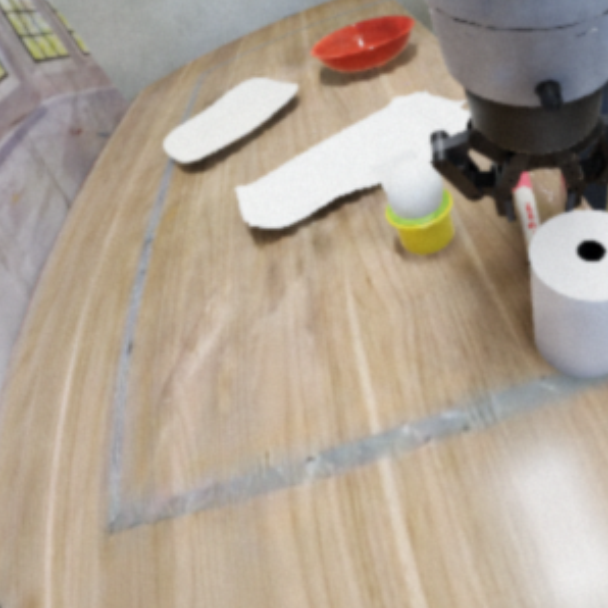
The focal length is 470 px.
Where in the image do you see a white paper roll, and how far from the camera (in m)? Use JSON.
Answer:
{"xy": [578, 327], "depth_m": 0.218}

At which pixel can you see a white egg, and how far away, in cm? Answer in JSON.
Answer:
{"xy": [413, 180], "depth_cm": 32.8}

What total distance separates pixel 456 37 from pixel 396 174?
6.91 inches

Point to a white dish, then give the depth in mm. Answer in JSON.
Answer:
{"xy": [184, 143], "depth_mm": 748}

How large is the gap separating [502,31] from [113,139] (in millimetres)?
1085

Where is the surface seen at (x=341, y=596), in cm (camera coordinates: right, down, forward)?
(1.3, 17.1, 23.9)

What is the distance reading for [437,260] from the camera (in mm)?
365

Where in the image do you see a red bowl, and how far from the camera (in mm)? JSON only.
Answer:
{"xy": [382, 33], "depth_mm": 703}

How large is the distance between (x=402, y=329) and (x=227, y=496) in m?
0.18

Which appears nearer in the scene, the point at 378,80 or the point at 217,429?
the point at 217,429

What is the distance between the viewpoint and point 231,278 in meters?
0.47

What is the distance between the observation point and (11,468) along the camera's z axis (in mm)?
467

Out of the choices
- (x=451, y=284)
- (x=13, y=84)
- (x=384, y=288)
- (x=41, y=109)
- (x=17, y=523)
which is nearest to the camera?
(x=451, y=284)

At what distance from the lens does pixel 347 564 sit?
25.0 centimetres

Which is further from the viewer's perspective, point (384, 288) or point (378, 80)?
point (378, 80)

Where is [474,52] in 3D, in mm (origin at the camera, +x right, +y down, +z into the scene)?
(61, -103, 161)

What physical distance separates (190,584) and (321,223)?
0.34 m

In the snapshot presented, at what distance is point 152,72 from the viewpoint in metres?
1.26

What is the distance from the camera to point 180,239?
0.56 metres

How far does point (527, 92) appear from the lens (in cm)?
16.7

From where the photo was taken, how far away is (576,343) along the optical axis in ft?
0.75
